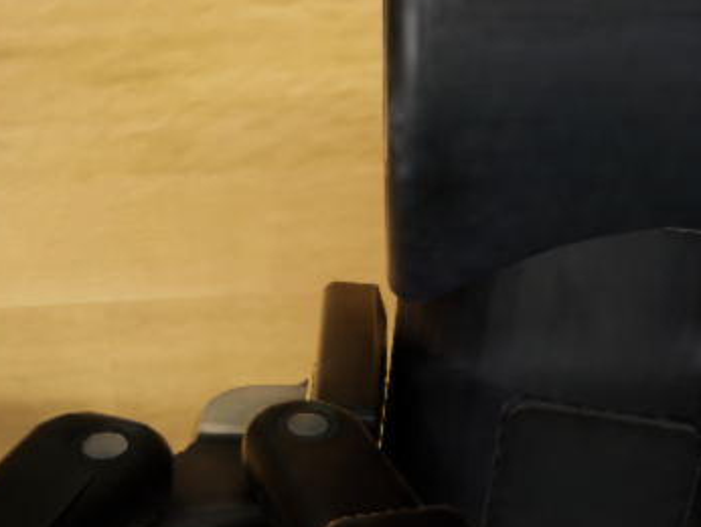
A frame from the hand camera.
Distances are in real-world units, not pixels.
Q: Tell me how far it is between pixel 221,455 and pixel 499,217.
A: I get 1.4 inches.
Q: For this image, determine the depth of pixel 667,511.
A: It's 5.2 inches away.
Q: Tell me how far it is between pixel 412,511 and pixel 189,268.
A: Roughly 5.7 inches in a straight line.
